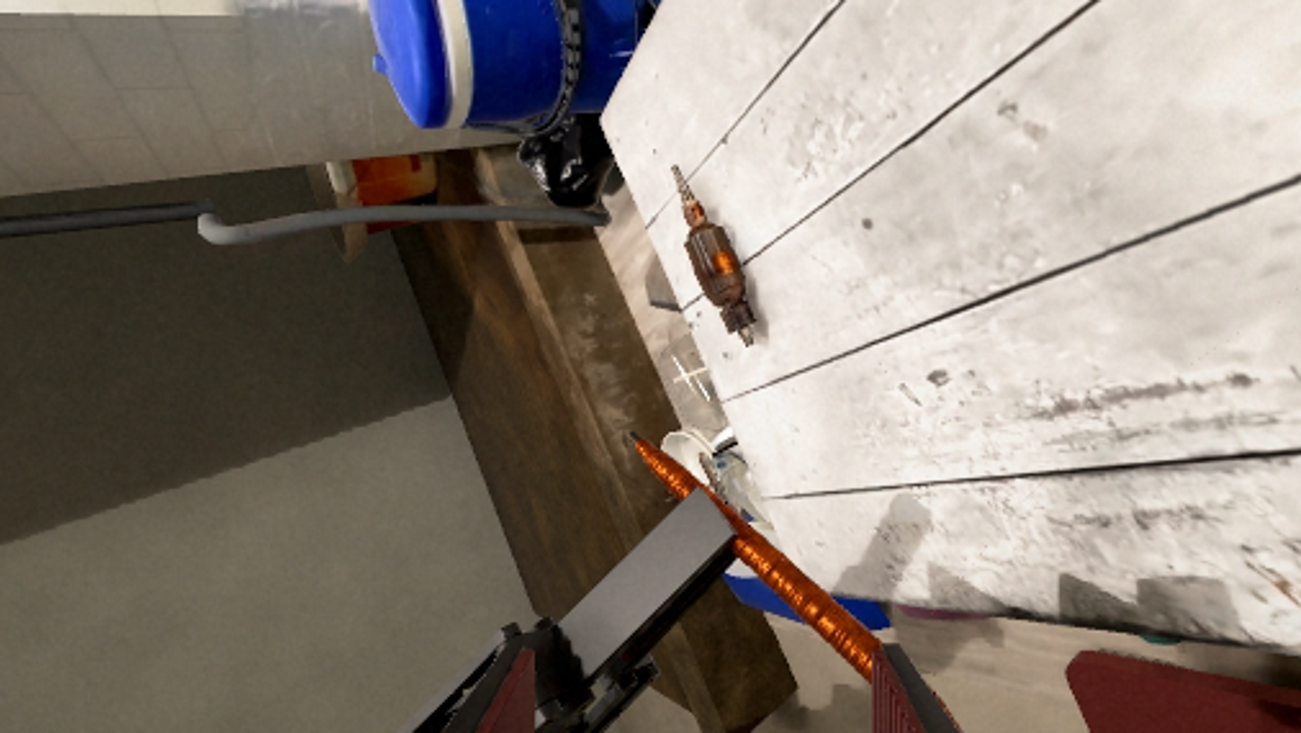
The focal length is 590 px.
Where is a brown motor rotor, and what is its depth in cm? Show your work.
Position in the image: (723, 291)
Opposite edges: (676, 164), (748, 346)
Size in the image = √((748 − 676)² + (346 − 164)²) = 196 px
True size ≈ 15.0 cm
Distance from the camera = focal length × true size / size in the image = 590 × 15.0 / 196 = 45.2 cm
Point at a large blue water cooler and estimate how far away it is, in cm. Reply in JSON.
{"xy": [487, 34], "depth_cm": 69.2}
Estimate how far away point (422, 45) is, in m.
0.659
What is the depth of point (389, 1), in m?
0.664
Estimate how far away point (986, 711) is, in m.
0.783
